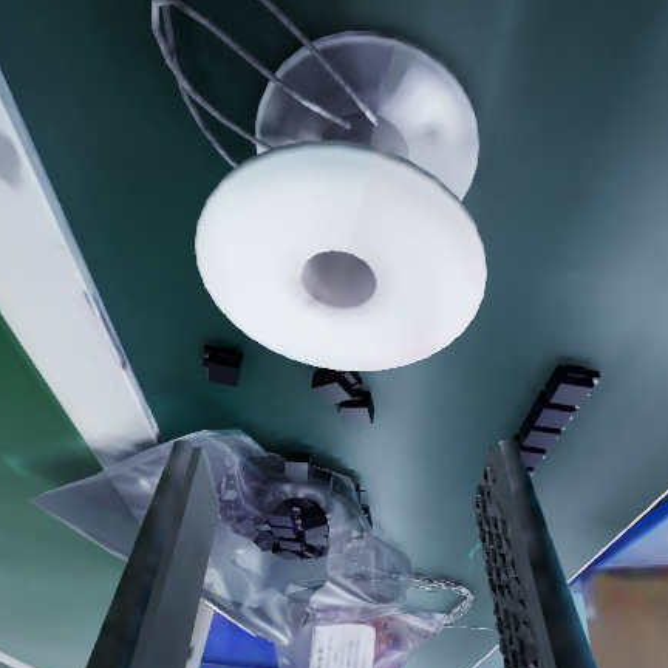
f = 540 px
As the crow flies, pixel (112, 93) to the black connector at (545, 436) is nine inches.
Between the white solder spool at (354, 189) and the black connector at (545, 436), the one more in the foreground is the white solder spool.
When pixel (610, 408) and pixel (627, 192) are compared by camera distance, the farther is pixel (610, 408).
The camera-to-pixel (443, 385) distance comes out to ten inches.
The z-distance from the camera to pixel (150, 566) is four inches.
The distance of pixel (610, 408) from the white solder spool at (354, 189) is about eight inches.
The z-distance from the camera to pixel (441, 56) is six inches.
